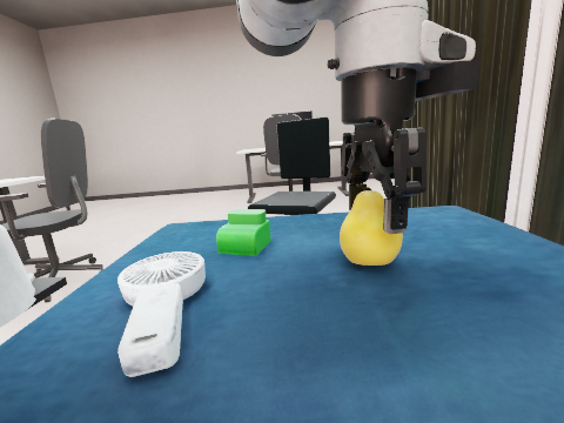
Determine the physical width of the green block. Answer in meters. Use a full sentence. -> The physical width of the green block comes out to 0.081 m.
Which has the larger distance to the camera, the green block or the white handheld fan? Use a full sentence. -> Of the green block and the white handheld fan, the camera is farther from the green block.
